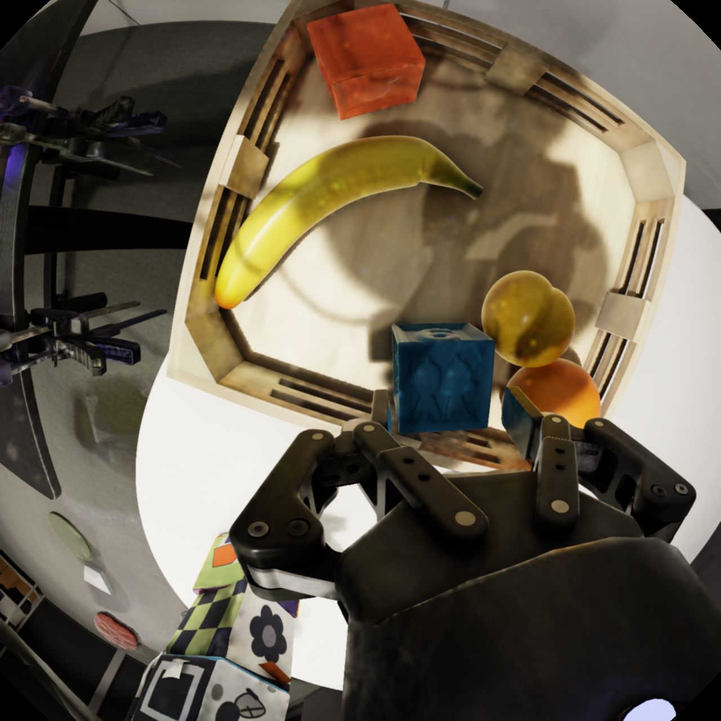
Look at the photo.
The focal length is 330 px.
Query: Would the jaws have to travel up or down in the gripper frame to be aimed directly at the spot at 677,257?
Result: up
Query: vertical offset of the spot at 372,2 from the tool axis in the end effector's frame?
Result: up 24.7 centimeters
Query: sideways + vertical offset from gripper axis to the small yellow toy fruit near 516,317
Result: right 4.0 centimeters, then up 4.3 centimeters
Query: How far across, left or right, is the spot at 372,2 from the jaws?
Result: left 3.9 centimeters
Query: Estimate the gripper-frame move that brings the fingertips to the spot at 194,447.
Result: left 19.9 centimeters, then down 8.5 centimeters, then forward 6.1 centimeters
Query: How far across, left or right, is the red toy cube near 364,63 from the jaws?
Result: left 4.3 centimeters
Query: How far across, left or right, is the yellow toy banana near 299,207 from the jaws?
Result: left 8.0 centimeters
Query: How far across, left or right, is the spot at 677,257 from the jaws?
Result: right 24.9 centimeters
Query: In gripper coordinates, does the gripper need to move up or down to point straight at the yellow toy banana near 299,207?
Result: up
